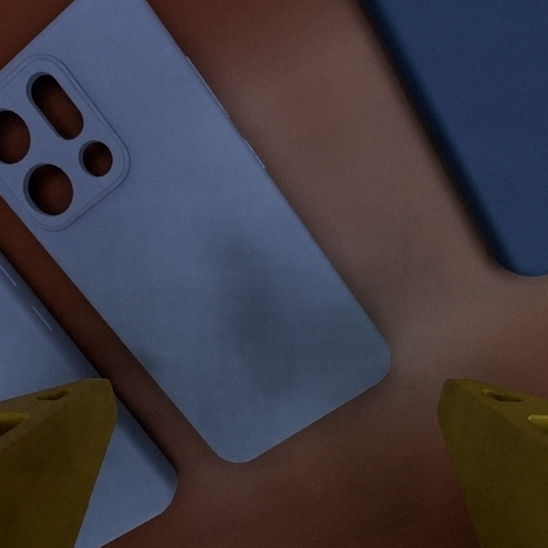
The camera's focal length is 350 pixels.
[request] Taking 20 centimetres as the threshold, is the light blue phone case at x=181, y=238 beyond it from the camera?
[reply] No
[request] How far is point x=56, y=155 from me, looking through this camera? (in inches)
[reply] Somewhere near 4.2 inches.
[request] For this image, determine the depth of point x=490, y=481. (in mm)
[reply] I'd estimate 74 millimetres.
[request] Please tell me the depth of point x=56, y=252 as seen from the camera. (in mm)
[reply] I'd estimate 113 millimetres.
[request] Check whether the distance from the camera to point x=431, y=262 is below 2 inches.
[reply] No
